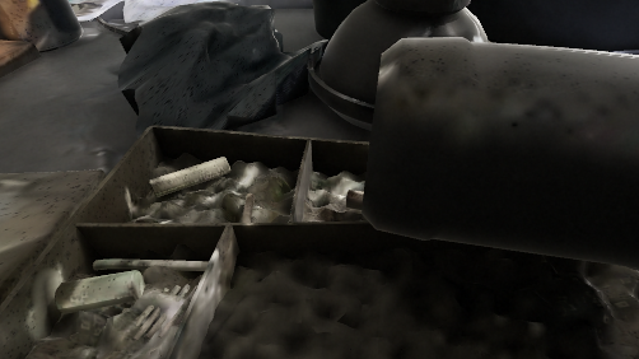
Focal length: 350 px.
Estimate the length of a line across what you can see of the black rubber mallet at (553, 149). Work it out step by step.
Actual span ≈ 6.1 cm
Edges: (544, 254), (562, 47)
Span in the image = √((562 - 544)² + (254 - 47)²) = 208 px
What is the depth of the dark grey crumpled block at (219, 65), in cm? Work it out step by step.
Actual span ≈ 15.0 cm
Edges: (118, 74), (310, 58)
Span in the image = √((310 - 118)² + (74 - 58)²) = 193 px
Depth = focal length × actual span / span in the image = 350 × 15.0 / 193 = 27.2 cm
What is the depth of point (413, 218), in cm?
10.9
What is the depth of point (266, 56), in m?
0.299
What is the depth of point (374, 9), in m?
0.255
